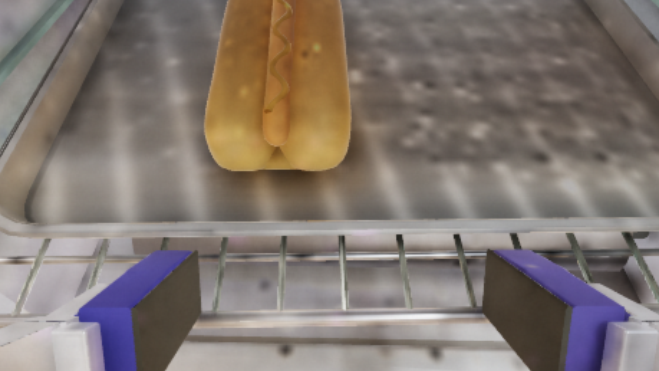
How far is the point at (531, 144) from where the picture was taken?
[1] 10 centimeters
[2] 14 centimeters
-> 2
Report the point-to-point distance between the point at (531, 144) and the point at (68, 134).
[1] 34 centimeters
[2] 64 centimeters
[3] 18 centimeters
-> 3
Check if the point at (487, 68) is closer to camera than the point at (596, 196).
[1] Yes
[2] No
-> 2
